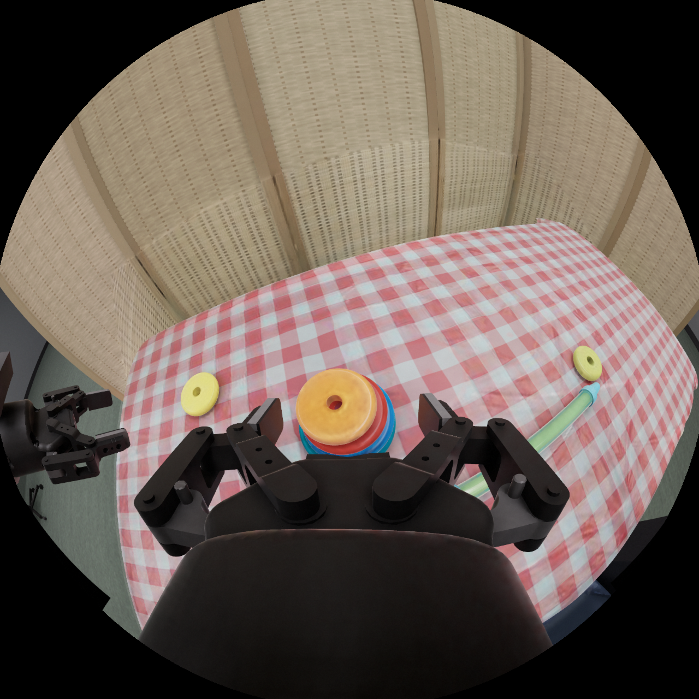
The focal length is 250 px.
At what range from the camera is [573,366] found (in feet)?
0.954

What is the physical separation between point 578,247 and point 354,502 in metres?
0.903

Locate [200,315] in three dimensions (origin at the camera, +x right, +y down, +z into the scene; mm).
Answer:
(-322, -72, 464)

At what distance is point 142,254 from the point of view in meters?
0.596

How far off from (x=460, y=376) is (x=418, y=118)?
2.339ft

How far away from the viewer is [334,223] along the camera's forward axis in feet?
2.361

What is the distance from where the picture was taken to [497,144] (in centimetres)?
60.3

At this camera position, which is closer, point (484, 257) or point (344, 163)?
point (484, 257)

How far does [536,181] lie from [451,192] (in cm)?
44.5

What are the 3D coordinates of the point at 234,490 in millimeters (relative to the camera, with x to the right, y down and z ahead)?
(-148, 181, 259)

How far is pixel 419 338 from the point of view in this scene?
361mm

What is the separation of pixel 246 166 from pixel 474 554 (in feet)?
2.610

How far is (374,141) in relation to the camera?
1.720ft

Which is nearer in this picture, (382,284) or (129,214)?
(382,284)

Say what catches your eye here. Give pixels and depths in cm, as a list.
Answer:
- orange disc (320,397): 25.6 cm
- small yellow green disc (590,367): 26.6 cm
- green toy water pump (535,442): 21.9 cm

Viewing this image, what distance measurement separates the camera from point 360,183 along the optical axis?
0.627m

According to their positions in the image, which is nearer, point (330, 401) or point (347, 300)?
point (330, 401)

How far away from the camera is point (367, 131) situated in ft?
1.634
